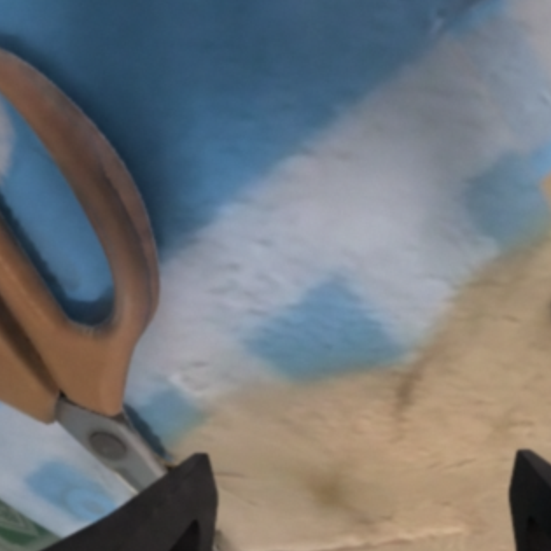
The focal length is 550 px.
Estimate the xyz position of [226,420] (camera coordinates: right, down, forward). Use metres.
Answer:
(-0.018, 0.049, 0.183)

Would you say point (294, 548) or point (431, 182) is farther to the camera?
point (294, 548)

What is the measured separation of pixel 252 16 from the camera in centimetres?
11.5

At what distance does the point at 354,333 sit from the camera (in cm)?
15.6

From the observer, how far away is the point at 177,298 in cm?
15.8

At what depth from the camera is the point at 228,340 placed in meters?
0.164

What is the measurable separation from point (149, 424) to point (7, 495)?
11.2 cm

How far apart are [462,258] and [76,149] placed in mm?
102

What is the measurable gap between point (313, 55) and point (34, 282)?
9.9 centimetres

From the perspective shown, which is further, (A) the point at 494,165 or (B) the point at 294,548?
(B) the point at 294,548

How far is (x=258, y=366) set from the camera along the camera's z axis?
0.168 metres

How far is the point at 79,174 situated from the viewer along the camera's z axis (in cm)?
12.8

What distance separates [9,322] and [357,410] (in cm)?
11.6

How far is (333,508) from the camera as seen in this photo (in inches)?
8.00

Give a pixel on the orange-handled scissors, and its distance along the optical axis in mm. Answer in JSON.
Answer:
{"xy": [18, 329], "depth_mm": 163}

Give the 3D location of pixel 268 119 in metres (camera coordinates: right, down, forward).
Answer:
(-0.002, -0.037, 0.127)

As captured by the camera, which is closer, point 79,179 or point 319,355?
point 79,179

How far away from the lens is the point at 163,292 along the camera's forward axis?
0.517 ft
